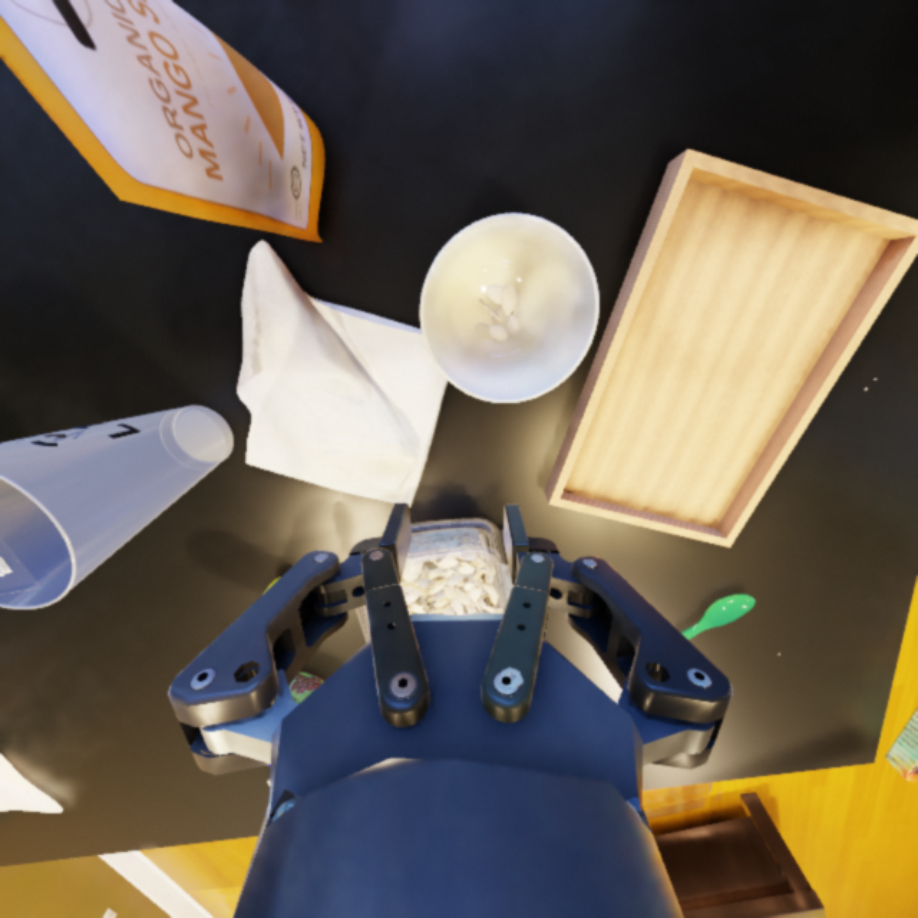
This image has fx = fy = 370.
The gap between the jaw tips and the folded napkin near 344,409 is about 190mm.
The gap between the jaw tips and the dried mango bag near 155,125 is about 204mm.
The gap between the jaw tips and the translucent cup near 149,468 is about 217mm.
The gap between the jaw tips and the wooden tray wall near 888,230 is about 359mm.
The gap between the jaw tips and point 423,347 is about 177mm.
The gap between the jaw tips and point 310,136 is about 269mm.
